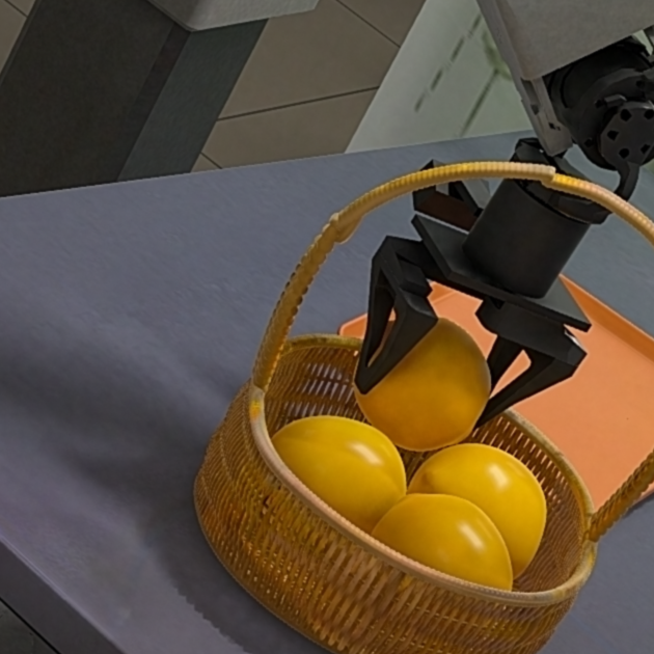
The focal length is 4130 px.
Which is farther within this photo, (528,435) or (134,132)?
(134,132)

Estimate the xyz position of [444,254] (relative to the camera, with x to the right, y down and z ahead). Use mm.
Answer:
(67, -41, 2366)

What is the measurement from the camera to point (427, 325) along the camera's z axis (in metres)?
2.362

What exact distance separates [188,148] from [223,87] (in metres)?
0.053

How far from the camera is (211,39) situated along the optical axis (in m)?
2.921

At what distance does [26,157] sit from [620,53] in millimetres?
727

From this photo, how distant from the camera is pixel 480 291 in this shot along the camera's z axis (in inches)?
93.00

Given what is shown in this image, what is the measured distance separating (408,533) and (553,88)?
0.881 feet

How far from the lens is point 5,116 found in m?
2.971

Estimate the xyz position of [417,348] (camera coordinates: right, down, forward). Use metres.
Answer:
(0.053, 0.012, 2.397)

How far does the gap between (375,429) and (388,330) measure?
0.218 feet

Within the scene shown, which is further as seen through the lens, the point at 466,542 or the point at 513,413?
the point at 513,413

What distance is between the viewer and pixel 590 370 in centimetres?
277.9

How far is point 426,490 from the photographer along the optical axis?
2.387 meters

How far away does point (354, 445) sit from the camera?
2354 mm

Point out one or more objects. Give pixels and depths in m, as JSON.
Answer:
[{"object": "wicker basket", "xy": [227, 481], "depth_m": 2.329}]

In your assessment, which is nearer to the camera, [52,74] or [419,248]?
[419,248]

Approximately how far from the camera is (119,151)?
292.9 cm
